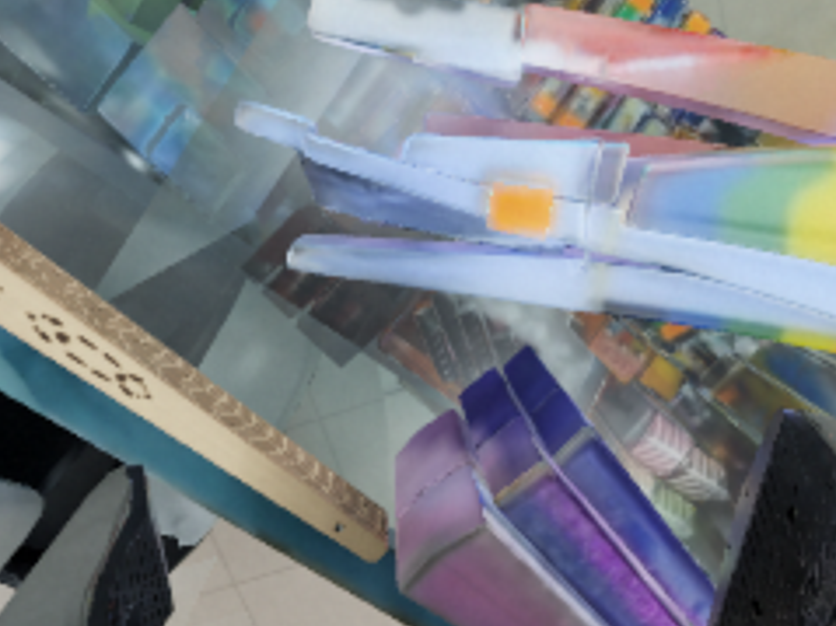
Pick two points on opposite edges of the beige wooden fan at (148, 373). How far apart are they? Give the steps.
True span ≈ 2.6 cm
Edges: (128, 405), (167, 346)
Span in the image = √((167 − 128)² + (405 − 346)²) = 71 px
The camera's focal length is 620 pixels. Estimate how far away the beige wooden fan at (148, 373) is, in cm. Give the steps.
Distance = focal length × true span / span in the image = 620 × 2.6 / 71 = 22.7 cm
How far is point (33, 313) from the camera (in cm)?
21.0
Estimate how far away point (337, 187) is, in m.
0.19
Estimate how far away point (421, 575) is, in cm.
17.9
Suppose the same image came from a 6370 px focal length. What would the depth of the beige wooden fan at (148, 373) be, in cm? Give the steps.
Distance = focal length × true span / span in the image = 6370 × 2.6 / 71 = 233.3 cm
